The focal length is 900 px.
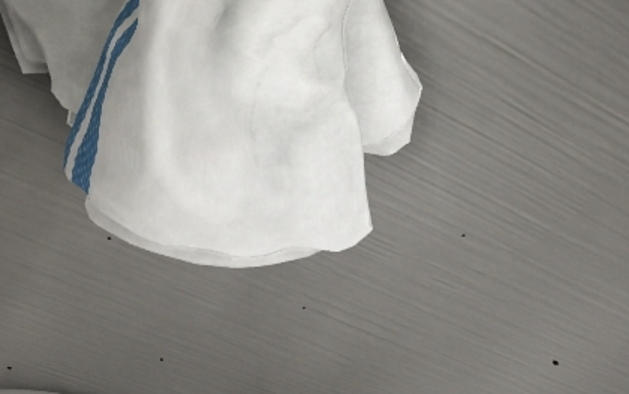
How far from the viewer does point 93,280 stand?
1.236 feet

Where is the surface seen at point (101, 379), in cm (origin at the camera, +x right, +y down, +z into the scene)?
(-10.0, 8.6, 42.2)

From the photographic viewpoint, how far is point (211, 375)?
0.422 meters

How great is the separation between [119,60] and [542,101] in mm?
170

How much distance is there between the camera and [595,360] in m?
0.424

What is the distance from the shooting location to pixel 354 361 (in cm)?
41.9

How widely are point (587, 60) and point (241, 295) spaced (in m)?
0.171

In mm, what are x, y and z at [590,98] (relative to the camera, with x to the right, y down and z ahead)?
(99, -35, 323)

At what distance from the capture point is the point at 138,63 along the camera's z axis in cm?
20.2

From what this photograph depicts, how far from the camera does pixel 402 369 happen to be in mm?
424

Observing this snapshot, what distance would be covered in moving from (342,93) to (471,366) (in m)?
0.223

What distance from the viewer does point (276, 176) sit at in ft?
0.760

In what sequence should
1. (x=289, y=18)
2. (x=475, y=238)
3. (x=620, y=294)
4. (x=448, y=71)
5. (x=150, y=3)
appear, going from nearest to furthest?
1. (x=150, y=3)
2. (x=289, y=18)
3. (x=448, y=71)
4. (x=475, y=238)
5. (x=620, y=294)

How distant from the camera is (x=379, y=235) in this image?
0.365 meters

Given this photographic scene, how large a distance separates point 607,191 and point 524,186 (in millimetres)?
33

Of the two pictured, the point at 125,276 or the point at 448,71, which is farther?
the point at 125,276

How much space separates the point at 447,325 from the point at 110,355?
0.154 metres

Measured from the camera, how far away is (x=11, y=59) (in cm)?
30.2

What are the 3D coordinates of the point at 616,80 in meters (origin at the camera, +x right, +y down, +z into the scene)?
(0.106, -0.041, 0.318)

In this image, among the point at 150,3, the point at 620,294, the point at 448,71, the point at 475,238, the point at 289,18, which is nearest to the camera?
the point at 150,3

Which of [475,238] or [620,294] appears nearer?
[475,238]

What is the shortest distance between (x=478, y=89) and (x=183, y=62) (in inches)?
5.62

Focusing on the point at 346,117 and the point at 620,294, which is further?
the point at 620,294
